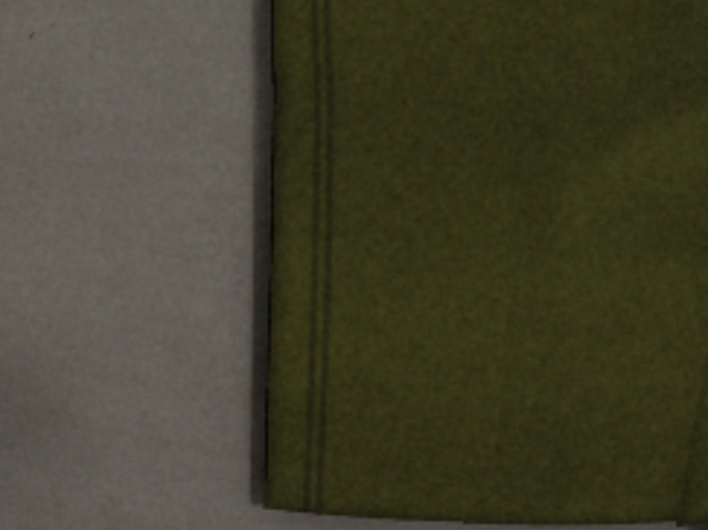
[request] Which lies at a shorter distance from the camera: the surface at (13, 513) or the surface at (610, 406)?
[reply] surface at (610, 406)
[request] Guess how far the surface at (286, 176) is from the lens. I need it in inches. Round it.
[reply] 8
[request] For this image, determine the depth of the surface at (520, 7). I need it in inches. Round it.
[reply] 7
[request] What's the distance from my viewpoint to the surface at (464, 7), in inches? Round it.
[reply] 7
